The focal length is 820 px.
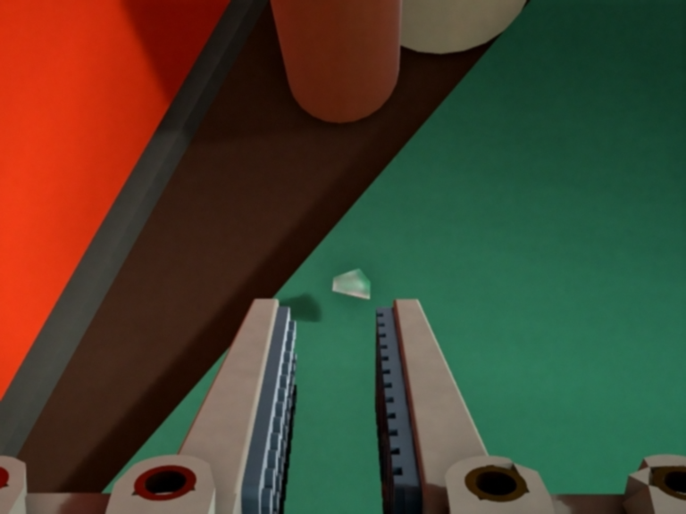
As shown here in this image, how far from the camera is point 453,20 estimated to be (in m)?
0.263

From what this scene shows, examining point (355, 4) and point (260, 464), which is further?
point (355, 4)

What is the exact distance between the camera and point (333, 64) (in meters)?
0.240

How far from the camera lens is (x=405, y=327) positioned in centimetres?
12.9

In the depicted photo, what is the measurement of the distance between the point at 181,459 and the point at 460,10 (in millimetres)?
207

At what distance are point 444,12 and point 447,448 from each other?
0.192 m

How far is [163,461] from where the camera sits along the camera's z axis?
0.273ft

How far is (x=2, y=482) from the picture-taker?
0.080 meters

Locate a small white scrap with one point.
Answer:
(350, 286)

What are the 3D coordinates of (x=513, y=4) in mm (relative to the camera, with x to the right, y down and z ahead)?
(56, -83, 270)

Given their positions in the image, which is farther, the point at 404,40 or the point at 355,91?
the point at 404,40

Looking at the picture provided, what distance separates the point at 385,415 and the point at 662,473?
3.9cm

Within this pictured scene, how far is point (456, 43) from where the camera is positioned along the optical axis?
27.6 cm

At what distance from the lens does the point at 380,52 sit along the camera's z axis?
24.3 cm

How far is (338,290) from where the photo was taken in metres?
0.225

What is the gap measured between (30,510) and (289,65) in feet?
0.636

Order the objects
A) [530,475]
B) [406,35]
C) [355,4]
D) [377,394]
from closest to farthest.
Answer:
[530,475] → [377,394] → [355,4] → [406,35]

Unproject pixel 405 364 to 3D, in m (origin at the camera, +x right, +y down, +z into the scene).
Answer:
(0.009, 0.015, 0.117)
